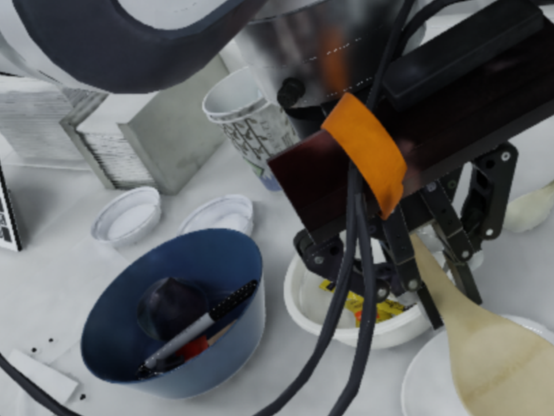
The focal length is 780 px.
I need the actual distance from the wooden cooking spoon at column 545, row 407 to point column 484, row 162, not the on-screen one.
132 millimeters
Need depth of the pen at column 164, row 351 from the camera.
696 millimeters
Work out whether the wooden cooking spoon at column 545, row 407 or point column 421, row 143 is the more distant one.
the wooden cooking spoon at column 545, row 407
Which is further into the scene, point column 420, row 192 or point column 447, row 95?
point column 420, row 192
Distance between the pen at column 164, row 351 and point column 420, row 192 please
357 millimeters
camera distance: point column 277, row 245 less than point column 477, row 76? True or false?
false
